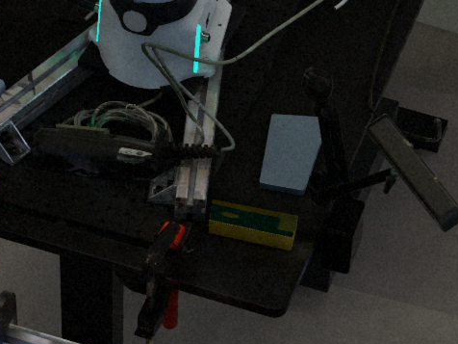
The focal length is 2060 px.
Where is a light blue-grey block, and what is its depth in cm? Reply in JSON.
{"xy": [284, 164], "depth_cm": 282.2}
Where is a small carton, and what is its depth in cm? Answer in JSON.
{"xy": [252, 230], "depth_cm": 272.0}
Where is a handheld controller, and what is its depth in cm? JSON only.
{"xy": [50, 141], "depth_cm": 275.3}
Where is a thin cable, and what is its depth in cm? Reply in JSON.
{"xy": [215, 120], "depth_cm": 274.2}
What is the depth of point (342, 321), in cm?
361.5
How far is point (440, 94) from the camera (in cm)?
401.8
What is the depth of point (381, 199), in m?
3.817
